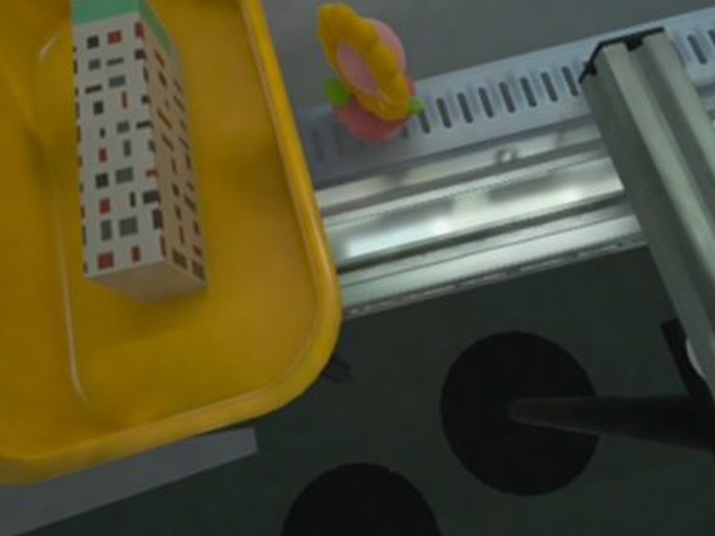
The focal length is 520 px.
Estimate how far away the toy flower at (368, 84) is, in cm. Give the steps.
Real size ≈ 6.3 cm
Edges: (339, 2), (387, 138)
Size in the image = √((387 − 339)² + (138 − 2)²) = 144 px
Depth = focal length × real size ÷ size in the image = 520 × 6.3 ÷ 144 = 22.8 cm
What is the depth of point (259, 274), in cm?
23.6
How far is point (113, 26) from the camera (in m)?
0.22
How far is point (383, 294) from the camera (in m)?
0.23
